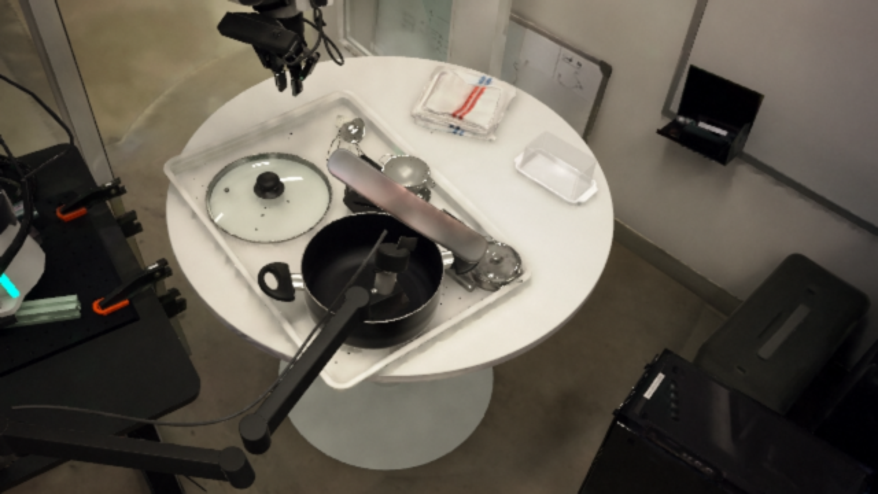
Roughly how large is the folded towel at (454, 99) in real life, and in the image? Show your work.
True size: about 17.8 cm
Edges: (423, 89), (494, 113)
Size in pixels = sqrt((494 - 423)^2 + (113 - 89)^2) = 75 px
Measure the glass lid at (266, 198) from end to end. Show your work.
True size: about 24.5 cm
Edges: (205, 198), (331, 198)
Size in pixels = 331 - 205 = 126 px
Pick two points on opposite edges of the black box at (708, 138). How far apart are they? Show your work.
True size: about 11.4 cm
Edges: (683, 128), (726, 146)
Size in pixels = sqrt((726 - 683)^2 + (146 - 128)^2) = 47 px
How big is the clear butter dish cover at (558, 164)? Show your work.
True size: about 16.2 cm
Edges: (525, 145), (591, 184)
Size in pixels = sqrt((591 - 525)^2 + (184 - 145)^2) = 77 px
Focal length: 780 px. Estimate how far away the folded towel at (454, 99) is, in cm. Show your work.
Distance = focal length * true size / size in pixels = 780 * 17.8 / 75 = 185.1 cm
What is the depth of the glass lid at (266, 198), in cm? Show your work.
Distance = focal length * true size / size in pixels = 780 * 24.5 / 126 = 151.7 cm
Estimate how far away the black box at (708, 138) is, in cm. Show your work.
Distance = focal length * true size / size in pixels = 780 * 11.4 / 47 = 189.2 cm
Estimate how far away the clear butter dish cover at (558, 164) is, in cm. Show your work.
Distance = focal length * true size / size in pixels = 780 * 16.2 / 77 = 164.1 cm
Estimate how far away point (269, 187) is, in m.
1.51
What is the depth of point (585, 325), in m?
2.30
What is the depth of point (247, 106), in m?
1.76
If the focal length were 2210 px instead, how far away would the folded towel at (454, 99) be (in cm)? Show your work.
Distance = focal length * true size / size in pixels = 2210 * 17.8 / 75 = 524.5 cm
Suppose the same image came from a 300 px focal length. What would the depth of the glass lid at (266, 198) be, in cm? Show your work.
Distance = focal length * true size / size in pixels = 300 * 24.5 / 126 = 58.3 cm
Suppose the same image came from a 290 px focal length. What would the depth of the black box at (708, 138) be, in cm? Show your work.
Distance = focal length * true size / size in pixels = 290 * 11.4 / 47 = 70.3 cm
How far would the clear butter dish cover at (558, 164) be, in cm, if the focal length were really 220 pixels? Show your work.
Distance = focal length * true size / size in pixels = 220 * 16.2 / 77 = 46.3 cm
